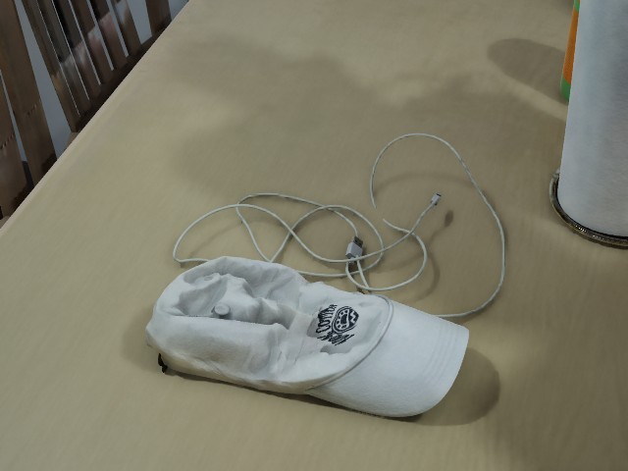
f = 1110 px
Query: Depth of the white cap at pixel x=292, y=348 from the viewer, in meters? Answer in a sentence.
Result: The white cap at pixel x=292, y=348 lies at roughly 0.989 metres from the camera.
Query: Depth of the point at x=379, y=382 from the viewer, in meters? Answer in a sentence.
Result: The point at x=379, y=382 lies at roughly 0.957 metres from the camera.
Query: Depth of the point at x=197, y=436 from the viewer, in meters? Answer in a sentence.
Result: The point at x=197, y=436 lies at roughly 0.959 metres from the camera.
